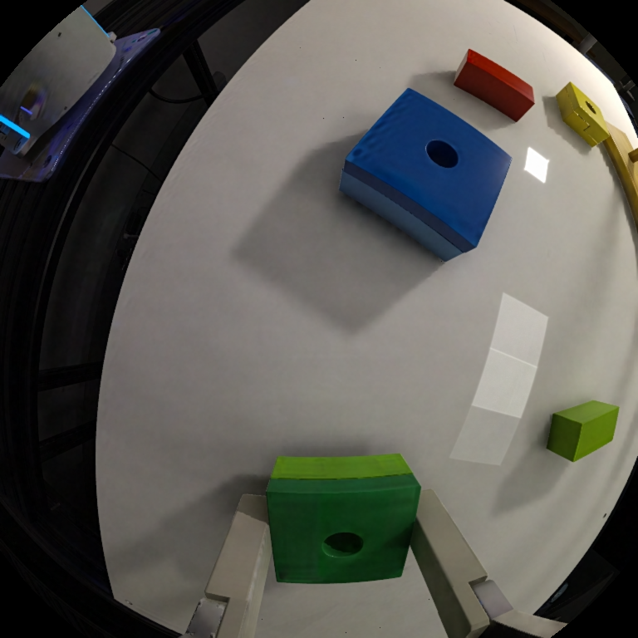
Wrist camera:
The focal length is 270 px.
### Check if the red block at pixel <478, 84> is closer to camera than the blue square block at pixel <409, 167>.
No.

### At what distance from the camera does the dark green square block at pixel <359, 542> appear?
8.9 centimetres.

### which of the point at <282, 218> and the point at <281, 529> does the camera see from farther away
The point at <282, 218>.

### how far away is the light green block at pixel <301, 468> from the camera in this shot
10.4 centimetres.

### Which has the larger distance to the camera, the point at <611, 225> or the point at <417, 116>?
The point at <611, 225>.

